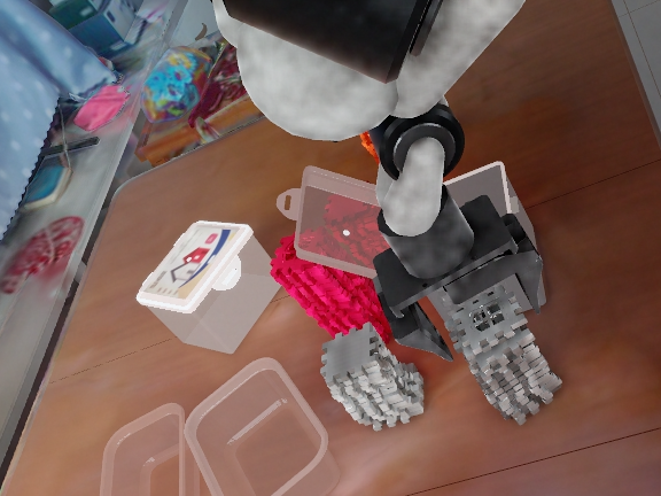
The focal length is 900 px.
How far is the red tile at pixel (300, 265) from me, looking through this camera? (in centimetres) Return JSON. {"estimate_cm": 82.6}
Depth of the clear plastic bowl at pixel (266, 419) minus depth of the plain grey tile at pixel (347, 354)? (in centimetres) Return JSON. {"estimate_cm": 12.8}
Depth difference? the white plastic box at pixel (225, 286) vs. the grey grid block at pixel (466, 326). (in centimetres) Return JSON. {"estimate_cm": 25.8}
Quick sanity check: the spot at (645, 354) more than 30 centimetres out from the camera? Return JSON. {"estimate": true}
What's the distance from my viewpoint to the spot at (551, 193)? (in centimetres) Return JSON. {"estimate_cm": 91.8}
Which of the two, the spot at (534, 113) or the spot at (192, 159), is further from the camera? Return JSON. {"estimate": "spot at (192, 159)"}
